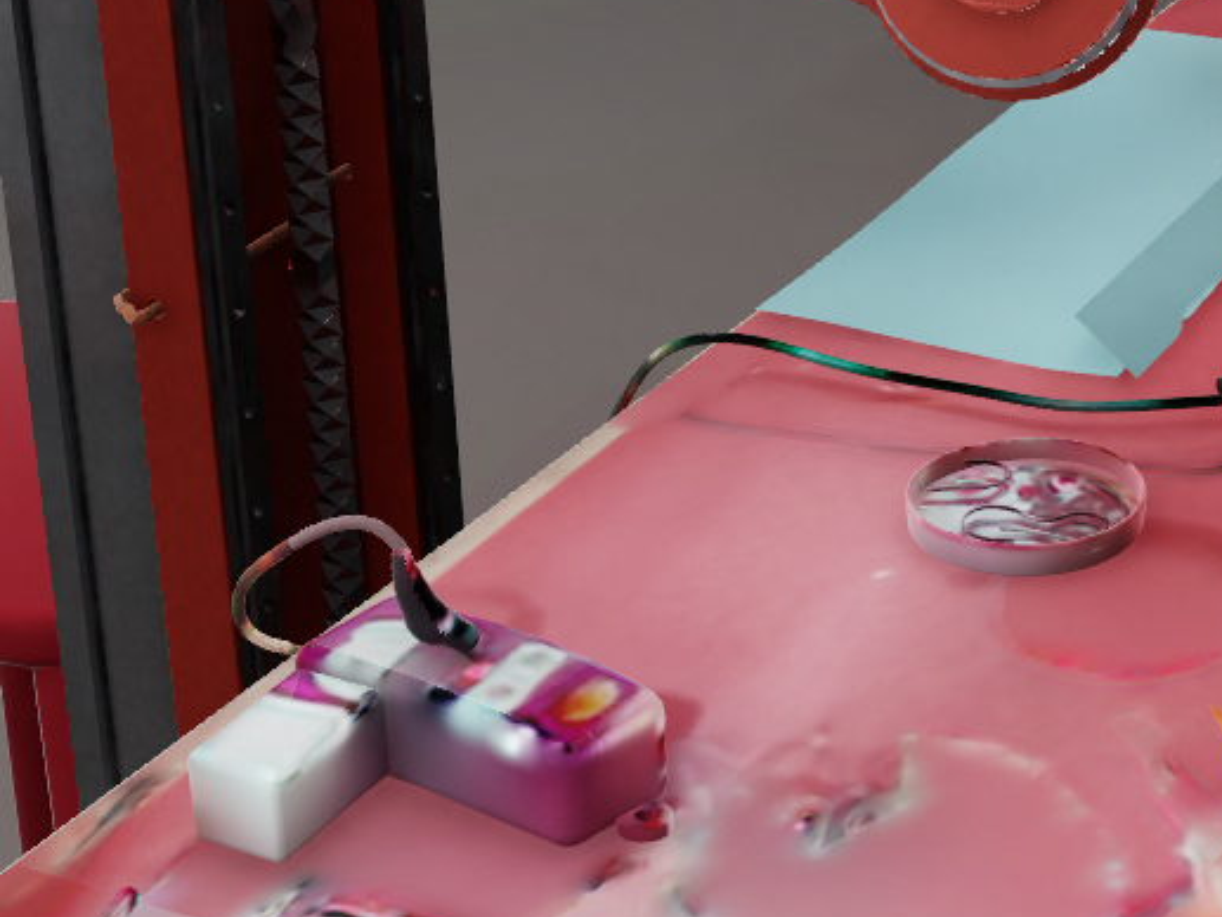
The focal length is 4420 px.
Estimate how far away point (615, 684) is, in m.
1.22
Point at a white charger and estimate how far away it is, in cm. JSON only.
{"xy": [341, 736], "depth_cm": 121.2}
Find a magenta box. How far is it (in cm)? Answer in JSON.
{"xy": [490, 745], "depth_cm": 120.6}
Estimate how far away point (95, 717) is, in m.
1.74
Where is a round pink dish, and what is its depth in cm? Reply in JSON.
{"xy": [1071, 497], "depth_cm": 137.7}
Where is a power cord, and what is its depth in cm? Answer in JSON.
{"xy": [811, 358], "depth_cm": 144.1}
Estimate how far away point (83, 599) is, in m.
1.72
